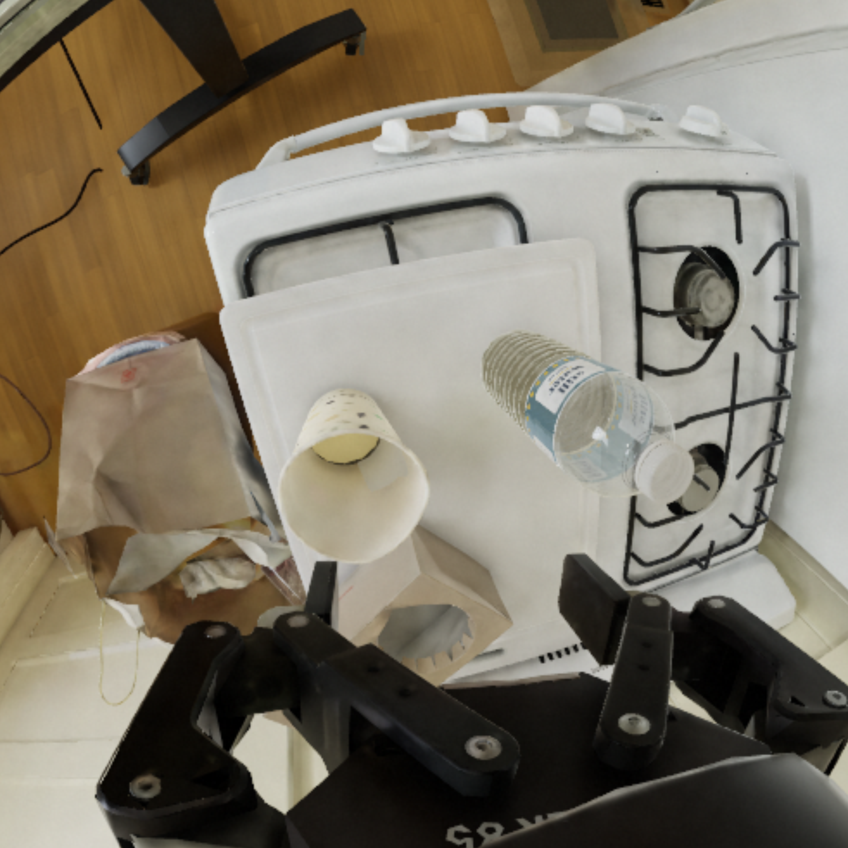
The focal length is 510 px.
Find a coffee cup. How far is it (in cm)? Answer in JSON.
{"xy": [342, 510], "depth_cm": 34.9}
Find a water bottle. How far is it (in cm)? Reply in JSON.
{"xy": [584, 406], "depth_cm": 23.1}
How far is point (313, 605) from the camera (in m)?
0.125
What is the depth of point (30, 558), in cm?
138.2
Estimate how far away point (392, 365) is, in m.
0.372
